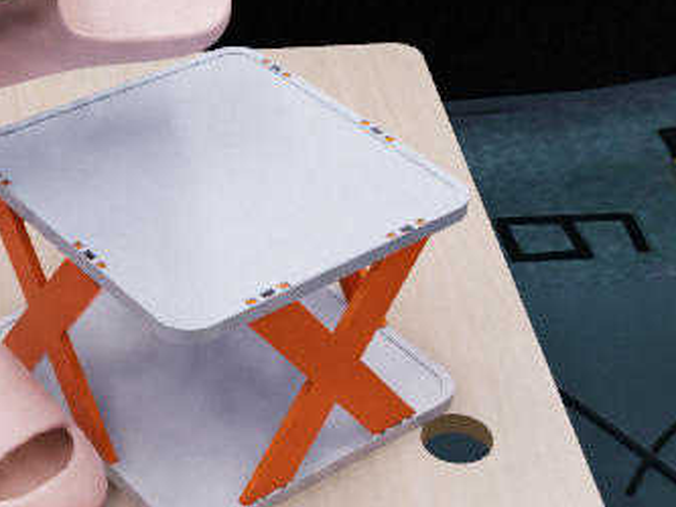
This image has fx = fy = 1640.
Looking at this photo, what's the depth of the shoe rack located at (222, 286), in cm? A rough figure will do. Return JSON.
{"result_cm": 98}
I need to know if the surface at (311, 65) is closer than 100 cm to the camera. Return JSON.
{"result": false}
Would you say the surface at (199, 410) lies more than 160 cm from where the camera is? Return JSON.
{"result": false}
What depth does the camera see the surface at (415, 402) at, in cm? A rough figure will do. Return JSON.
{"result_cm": 115}
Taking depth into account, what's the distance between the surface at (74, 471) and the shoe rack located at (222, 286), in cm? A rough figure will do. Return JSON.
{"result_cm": 16}
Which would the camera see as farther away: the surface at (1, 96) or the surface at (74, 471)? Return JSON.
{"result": "surface at (1, 96)"}
